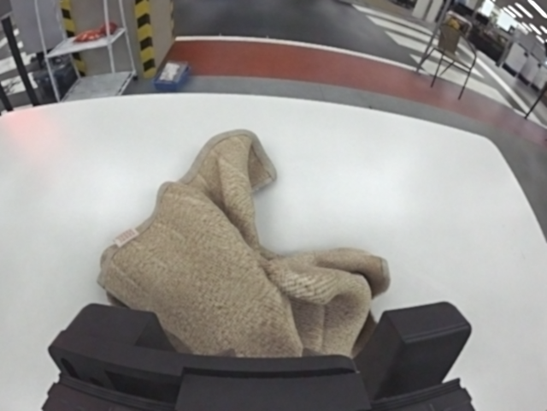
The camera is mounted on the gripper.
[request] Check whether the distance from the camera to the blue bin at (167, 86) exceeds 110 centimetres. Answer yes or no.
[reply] Yes.
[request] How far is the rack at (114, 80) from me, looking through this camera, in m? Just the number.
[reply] 1.405
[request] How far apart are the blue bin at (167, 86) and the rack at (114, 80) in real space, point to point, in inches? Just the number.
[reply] 15.7
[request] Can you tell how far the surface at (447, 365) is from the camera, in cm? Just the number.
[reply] 4.6
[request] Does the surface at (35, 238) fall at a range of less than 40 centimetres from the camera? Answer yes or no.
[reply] Yes.
